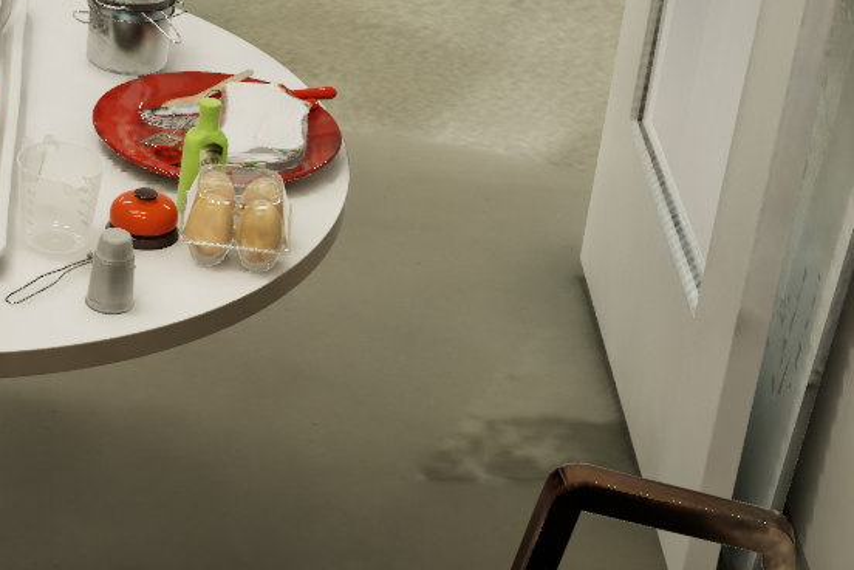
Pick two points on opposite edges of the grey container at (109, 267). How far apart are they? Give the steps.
True span ≈ 7.8 cm
Opposite edges: (109, 228), (109, 314)
Span in the image = 314 − 228 = 86 px
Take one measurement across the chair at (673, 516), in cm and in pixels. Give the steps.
True span ≈ 23.6 cm
Opposite edges: (531, 516), (784, 516)
Span in the image = 784 − 531 = 253 px
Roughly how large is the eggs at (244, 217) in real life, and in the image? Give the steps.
True span ≈ 10.6 cm
Opposite edges: (181, 211), (292, 222)
Span in the image = √((292 − 181)² + (222 − 211)²) = 112 px
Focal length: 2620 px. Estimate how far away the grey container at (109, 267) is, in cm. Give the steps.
Depth = focal length × true span ÷ span in the image = 2620 × 7.8 ÷ 86 = 237.6 cm
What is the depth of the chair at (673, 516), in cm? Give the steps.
Depth = focal length × true span ÷ span in the image = 2620 × 23.6 ÷ 253 = 244.4 cm
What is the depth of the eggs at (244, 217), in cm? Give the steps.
Depth = focal length × true span ÷ span in the image = 2620 × 10.6 ÷ 112 = 248.0 cm
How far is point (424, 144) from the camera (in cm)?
447.9
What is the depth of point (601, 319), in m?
3.95
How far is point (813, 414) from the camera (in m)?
3.29
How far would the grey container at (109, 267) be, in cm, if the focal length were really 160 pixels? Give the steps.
Depth = focal length × true span ÷ span in the image = 160 × 7.8 ÷ 86 = 14.5 cm
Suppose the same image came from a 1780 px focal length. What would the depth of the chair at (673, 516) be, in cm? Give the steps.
Depth = focal length × true span ÷ span in the image = 1780 × 23.6 ÷ 253 = 166.0 cm
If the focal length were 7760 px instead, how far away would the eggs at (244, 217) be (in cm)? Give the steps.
Depth = focal length × true span ÷ span in the image = 7760 × 10.6 ÷ 112 = 734.4 cm
